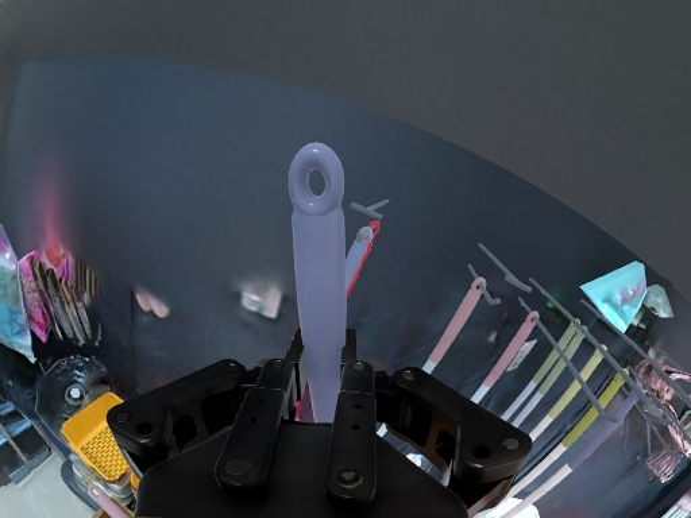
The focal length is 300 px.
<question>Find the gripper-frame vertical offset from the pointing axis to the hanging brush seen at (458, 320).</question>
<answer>Down 97 mm</answer>
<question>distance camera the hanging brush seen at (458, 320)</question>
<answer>Around 427 mm</answer>
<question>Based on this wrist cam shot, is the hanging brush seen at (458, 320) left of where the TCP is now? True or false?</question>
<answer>False</answer>
